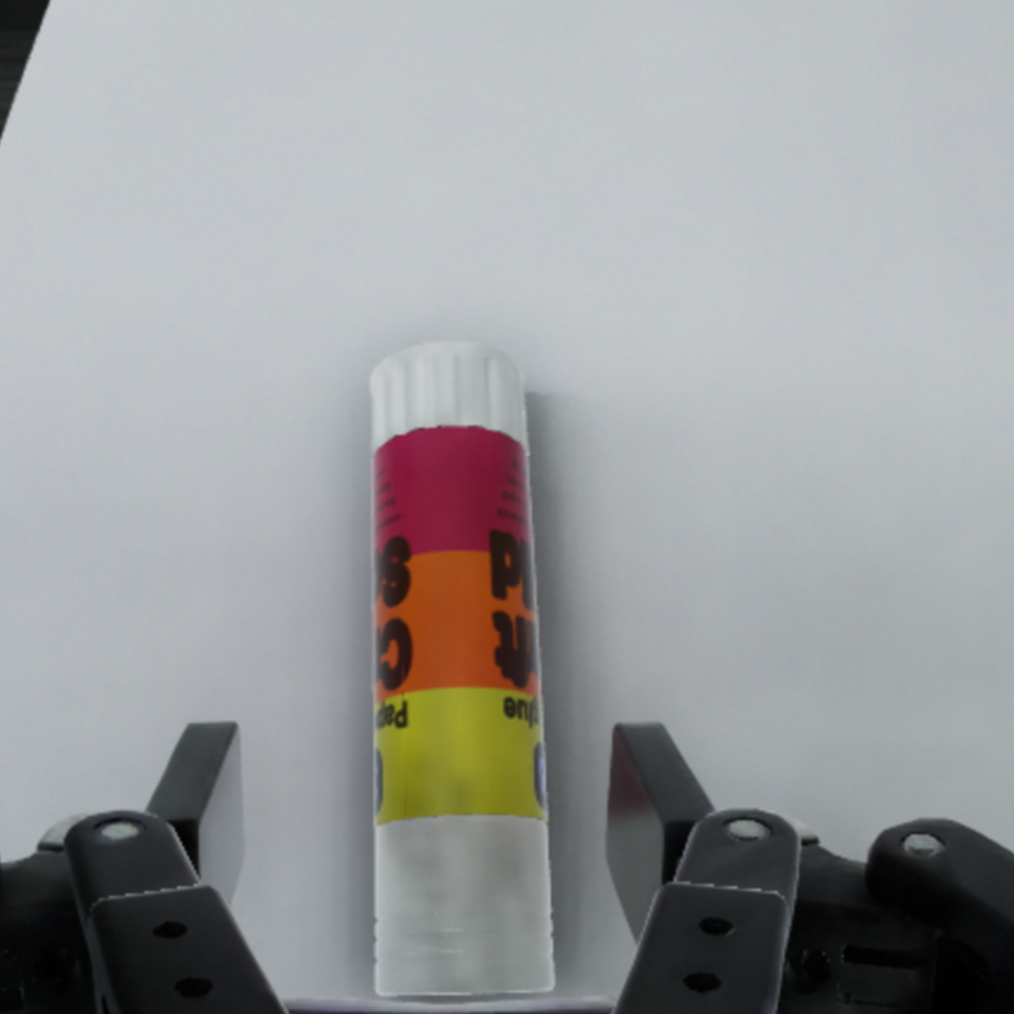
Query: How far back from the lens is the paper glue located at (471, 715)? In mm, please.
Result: I'd say 193 millimeters.
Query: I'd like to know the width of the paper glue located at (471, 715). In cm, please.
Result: About 2.8 centimeters, judging by the image.
